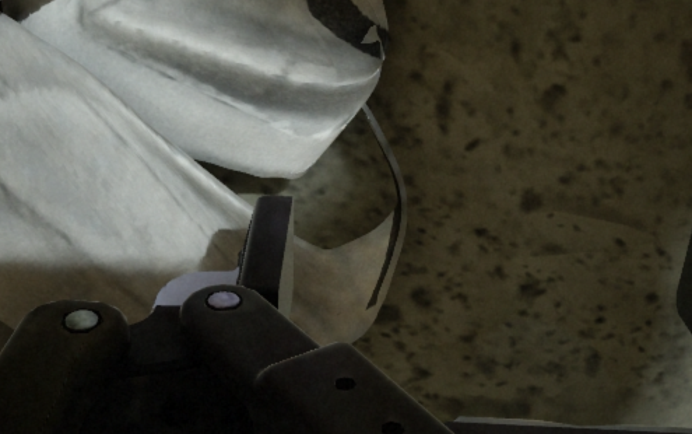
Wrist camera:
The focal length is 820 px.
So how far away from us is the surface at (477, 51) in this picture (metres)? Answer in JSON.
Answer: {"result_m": 0.225}
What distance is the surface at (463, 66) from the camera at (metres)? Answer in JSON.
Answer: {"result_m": 0.227}
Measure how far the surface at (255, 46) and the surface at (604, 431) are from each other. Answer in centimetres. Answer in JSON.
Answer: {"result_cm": 13.4}
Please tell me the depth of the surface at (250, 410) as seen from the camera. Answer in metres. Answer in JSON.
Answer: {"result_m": 0.099}
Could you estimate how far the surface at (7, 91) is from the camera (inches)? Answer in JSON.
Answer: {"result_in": 7.3}
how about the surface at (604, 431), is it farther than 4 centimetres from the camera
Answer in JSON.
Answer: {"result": true}
